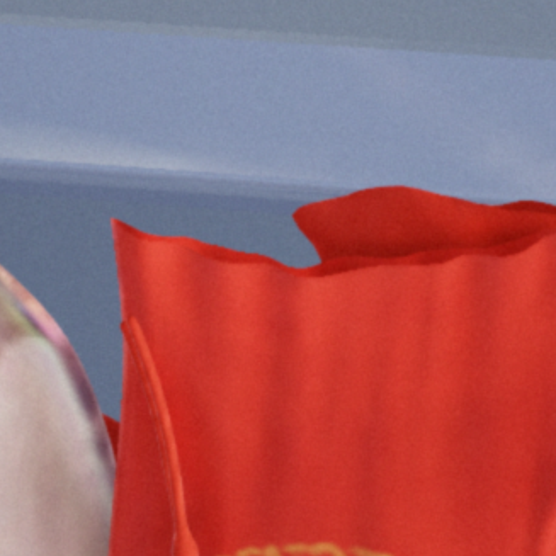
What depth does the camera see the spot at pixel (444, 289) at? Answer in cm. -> 21.6
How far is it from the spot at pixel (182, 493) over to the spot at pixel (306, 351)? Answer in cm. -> 3.5
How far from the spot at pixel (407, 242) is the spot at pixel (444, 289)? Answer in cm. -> 1.3
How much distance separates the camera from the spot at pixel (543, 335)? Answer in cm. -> 22.1
